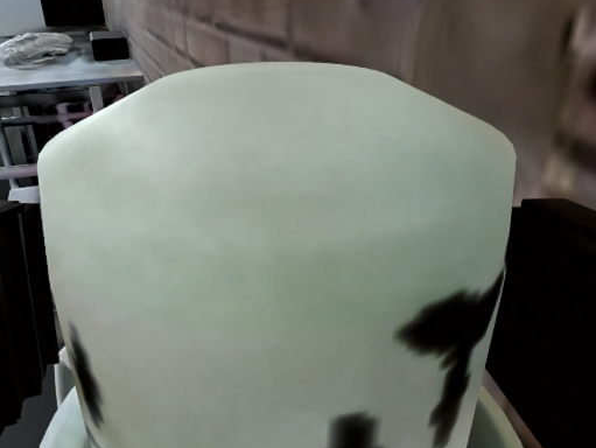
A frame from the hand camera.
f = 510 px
**distance camera pixel 137,257
Tell me briefly.**
Around 4.6 centimeters.

**Give me the depth of pixel 547,277. Answer in a sentence.**
The depth is 6.7 centimeters.

**Work out how far pixel 98,434 is from the camera's viewpoint. Answer in a sentence.**
Its depth is about 6.3 centimeters.

**Distance of pixel 259,252 from the lens? Tell me briefly.**
Roughly 4.3 centimeters from the viewpoint.

**Quick one: depth of pixel 335,376? Answer in a sentence.**
Its depth is about 4.8 centimeters.

**Depth of pixel 427,195 from the viewer? Tell me briefly.**
4.8 centimeters from the camera.

**Compute the depth of pixel 546,363 in camera coordinates. Tell me briefly.**
Roughly 6.6 centimeters from the viewpoint.

**How far apart are pixel 547,277 and pixel 335,376 in real space, point to point? Tell me briefly.**
Roughly 3.4 centimeters in a straight line.

